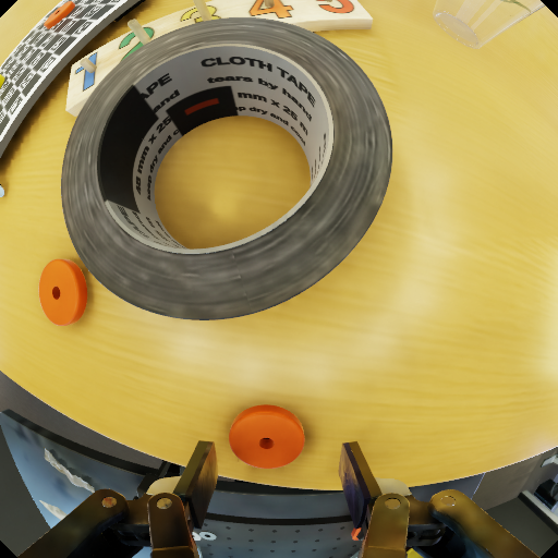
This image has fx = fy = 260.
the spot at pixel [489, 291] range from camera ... 0.12 m
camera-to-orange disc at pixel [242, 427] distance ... 0.11 m
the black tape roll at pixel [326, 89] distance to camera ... 0.07 m
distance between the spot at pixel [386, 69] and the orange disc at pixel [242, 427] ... 0.22 m
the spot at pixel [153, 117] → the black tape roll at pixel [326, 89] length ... 0.07 m
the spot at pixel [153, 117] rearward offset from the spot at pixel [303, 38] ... 0.02 m
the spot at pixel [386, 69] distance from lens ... 0.12 m
